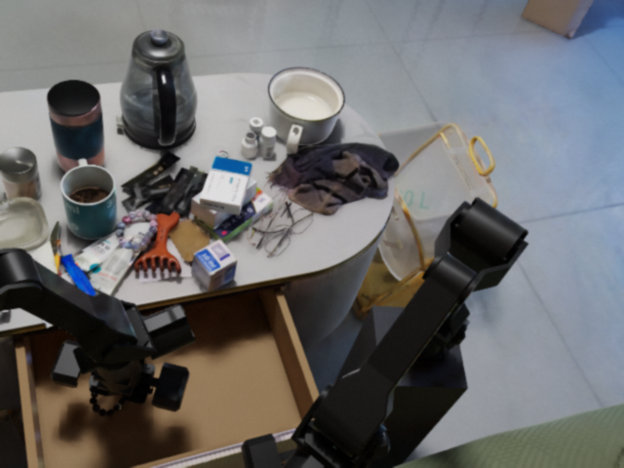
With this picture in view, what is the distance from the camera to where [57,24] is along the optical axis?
6.810 feet

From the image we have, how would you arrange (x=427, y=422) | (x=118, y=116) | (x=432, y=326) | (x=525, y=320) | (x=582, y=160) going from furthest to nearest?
(x=582, y=160)
(x=525, y=320)
(x=118, y=116)
(x=427, y=422)
(x=432, y=326)

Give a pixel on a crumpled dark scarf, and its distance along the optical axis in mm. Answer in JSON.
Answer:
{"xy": [313, 175], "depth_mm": 1248}

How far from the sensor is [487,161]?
2.06 metres

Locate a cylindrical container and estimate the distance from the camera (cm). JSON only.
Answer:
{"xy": [81, 148], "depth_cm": 111.5}

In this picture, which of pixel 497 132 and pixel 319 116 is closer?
pixel 319 116

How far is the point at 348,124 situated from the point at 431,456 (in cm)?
64.5

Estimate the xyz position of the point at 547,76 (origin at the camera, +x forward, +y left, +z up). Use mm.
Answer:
(2370, -815, 545)

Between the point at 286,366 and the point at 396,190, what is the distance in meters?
0.43

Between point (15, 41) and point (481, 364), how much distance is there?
5.204 ft

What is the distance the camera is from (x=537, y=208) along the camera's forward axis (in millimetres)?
1982

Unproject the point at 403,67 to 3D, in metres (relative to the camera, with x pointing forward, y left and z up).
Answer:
(2.255, -0.300, 0.548)

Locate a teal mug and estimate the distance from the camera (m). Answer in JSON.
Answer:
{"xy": [98, 208], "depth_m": 1.040}

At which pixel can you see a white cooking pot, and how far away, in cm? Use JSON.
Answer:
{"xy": [303, 90], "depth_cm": 135.3}

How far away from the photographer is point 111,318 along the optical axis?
0.81 m

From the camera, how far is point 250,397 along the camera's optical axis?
1.13 m

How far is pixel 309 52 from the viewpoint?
7.269 feet

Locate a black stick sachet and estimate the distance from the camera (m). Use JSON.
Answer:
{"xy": [139, 181], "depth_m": 1.172}

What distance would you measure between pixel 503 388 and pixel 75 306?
1.16 meters

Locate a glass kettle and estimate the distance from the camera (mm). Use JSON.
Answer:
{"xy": [153, 66], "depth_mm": 1110}

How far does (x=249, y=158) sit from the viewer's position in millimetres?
1264

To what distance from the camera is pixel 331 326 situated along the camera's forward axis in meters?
1.40

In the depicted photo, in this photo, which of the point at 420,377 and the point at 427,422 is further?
the point at 427,422
